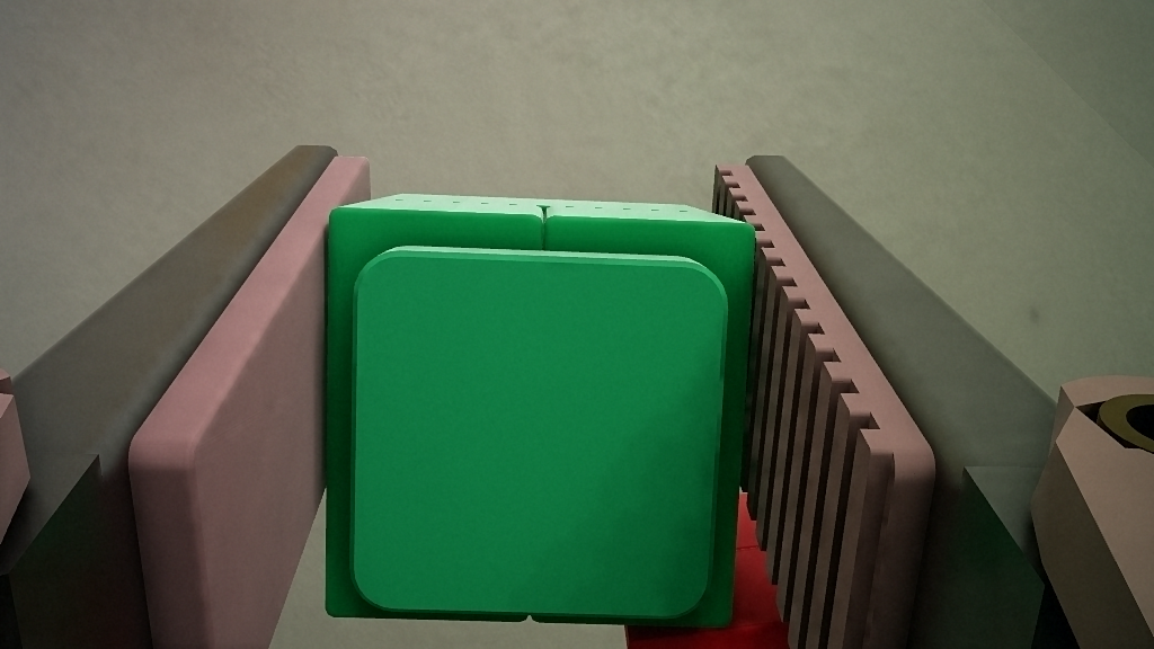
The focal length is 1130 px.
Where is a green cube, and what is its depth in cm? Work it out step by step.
Location: (565, 467)
Opposite edges: (326, 404), (744, 415)
Span in pixels = sqrt((744 - 326)^2 + (415 - 404)^2) = 418 px
Physical span ≈ 3.2 cm
Distance from the camera = focal length * physical span / span in pixels = 1130 * 3.2 / 418 = 8.7 cm
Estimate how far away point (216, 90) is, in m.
0.228
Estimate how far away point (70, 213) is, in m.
0.230
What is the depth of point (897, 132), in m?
0.234
